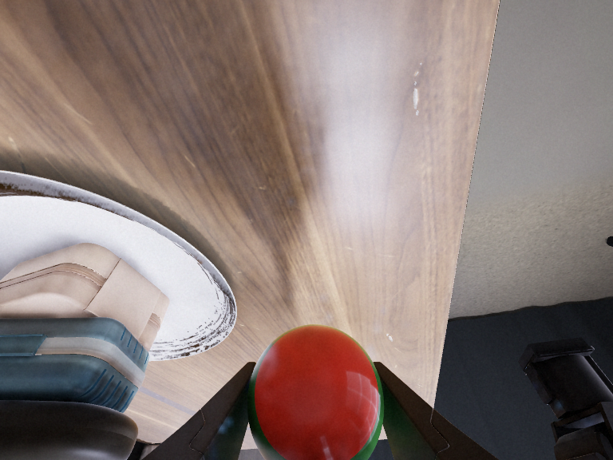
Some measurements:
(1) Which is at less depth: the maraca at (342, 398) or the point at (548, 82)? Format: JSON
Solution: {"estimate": "maraca at (342, 398)"}
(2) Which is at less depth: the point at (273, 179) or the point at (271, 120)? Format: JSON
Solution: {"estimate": "point at (271, 120)"}
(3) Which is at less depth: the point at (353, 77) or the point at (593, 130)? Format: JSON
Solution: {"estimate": "point at (353, 77)"}
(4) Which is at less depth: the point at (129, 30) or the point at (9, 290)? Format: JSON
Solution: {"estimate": "point at (129, 30)"}
